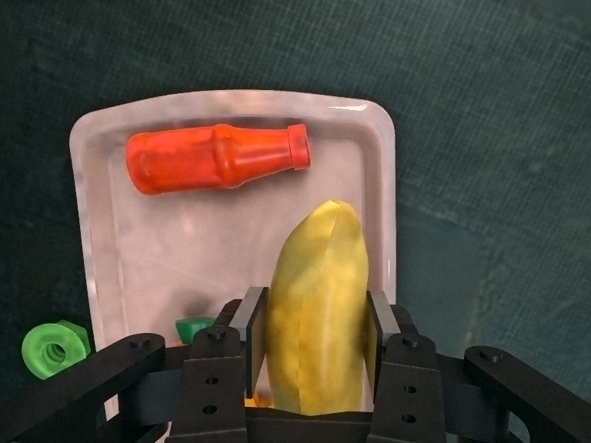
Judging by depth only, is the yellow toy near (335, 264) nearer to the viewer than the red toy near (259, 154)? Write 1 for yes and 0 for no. 1
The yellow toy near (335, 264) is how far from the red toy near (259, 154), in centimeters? 7.2
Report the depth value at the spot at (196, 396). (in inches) 3.1
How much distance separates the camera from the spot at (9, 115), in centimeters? 21.7
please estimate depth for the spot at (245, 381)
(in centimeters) 12.3
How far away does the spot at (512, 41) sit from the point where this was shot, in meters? 0.198
